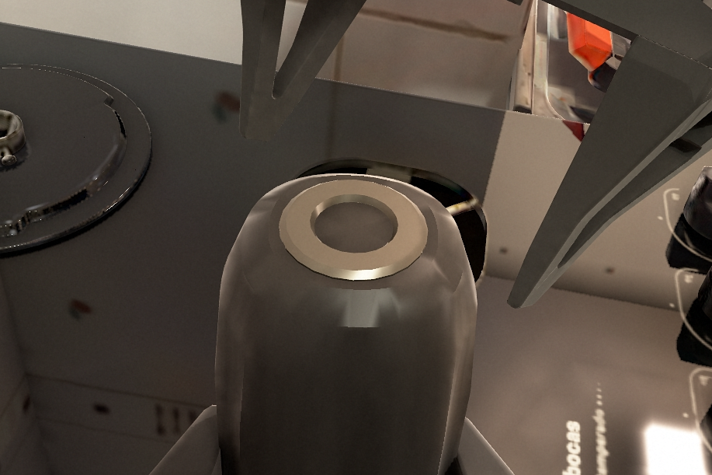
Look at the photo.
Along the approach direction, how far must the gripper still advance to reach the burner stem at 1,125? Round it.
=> 0.36m
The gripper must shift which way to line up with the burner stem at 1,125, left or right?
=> left
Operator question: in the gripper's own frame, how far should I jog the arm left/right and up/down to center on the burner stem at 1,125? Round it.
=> left: 0.19m / down: 0.11m
